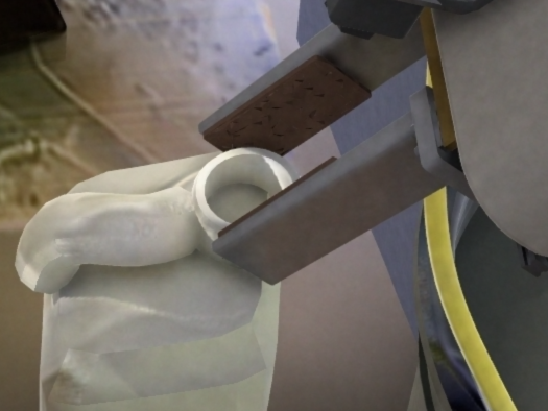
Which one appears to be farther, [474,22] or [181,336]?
[181,336]

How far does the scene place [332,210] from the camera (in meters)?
0.757

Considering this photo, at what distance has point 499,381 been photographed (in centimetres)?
80.7

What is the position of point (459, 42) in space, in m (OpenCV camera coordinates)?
(0.051, -0.045, 0.718)

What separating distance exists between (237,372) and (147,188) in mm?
68

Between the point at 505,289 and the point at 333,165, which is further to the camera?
the point at 505,289

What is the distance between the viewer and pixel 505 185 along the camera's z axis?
68.9cm

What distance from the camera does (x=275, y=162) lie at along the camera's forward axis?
0.797 m

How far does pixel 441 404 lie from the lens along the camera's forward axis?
2.707 feet

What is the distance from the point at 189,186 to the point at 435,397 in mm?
122

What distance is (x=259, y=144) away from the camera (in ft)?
2.631

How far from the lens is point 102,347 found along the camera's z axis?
0.776 meters

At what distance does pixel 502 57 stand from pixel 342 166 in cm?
6.6

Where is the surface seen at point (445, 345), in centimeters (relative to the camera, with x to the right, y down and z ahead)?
(5.4, 4.5, 82.9)

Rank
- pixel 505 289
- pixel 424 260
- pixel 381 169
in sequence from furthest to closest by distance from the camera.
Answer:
1. pixel 505 289
2. pixel 424 260
3. pixel 381 169

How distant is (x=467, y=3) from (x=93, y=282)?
0.503 ft

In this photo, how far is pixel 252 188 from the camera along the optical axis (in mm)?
808

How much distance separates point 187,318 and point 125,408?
0.034 metres

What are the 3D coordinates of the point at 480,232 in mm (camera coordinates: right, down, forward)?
(73, 9, 920)

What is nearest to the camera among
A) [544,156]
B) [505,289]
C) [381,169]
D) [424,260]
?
[544,156]

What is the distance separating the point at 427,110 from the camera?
28.39 inches

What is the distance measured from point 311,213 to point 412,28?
6.4cm

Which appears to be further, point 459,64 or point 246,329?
point 246,329
